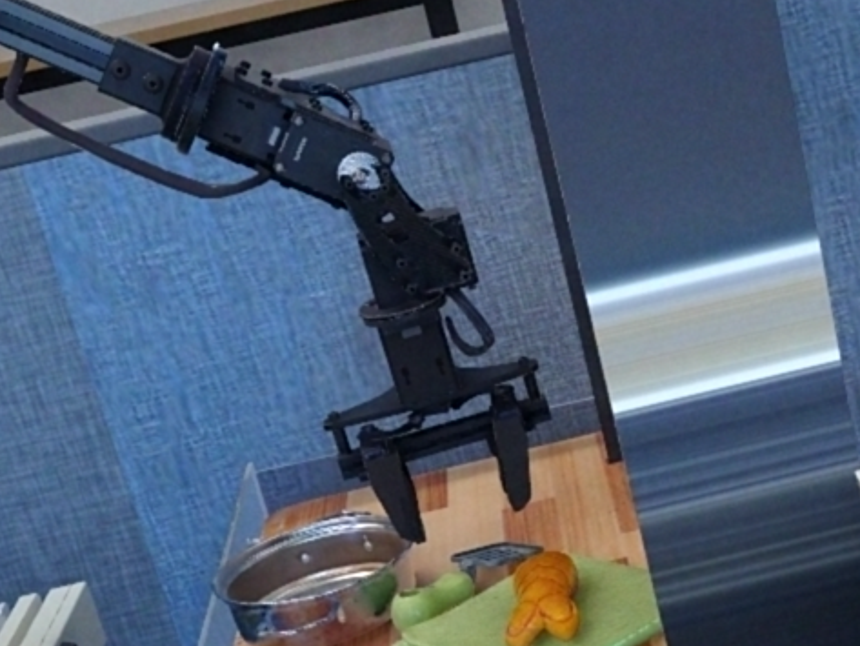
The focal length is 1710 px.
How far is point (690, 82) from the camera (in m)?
0.583
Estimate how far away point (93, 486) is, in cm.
108.0
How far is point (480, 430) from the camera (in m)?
0.810
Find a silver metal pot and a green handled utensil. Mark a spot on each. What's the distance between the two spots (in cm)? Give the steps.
Silver metal pot: pixel (337, 568), depth: about 90.2 cm
Green handled utensil: pixel (462, 585), depth: about 83.5 cm
Difference across the image: about 7.4 cm
Depth difference = 90.2 - 83.5 = 6.7 cm
Distance = sqrt(difference across the image^2 + depth difference^2) = sqrt(7.4^2 + 6.7^2) = 10.0 cm
